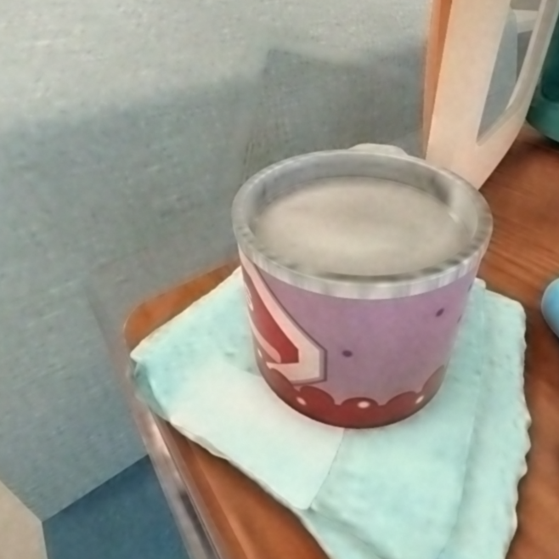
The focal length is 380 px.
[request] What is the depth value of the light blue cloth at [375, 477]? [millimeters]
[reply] 103
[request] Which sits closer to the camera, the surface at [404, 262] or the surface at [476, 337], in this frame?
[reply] surface at [404, 262]
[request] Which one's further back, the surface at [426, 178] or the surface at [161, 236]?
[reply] surface at [161, 236]
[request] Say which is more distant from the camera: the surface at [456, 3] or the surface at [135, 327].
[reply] surface at [135, 327]
